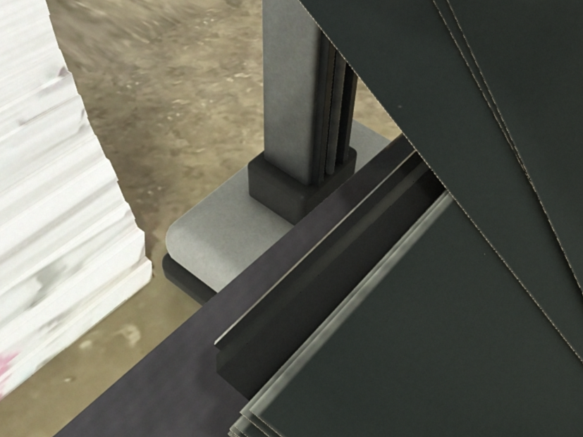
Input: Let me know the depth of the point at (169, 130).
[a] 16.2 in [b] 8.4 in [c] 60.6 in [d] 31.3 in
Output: c
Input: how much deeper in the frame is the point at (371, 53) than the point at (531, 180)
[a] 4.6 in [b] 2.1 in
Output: b
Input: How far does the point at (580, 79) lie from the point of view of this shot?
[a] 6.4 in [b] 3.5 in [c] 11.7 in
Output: c
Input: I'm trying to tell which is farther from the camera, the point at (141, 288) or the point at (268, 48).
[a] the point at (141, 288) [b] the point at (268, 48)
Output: a
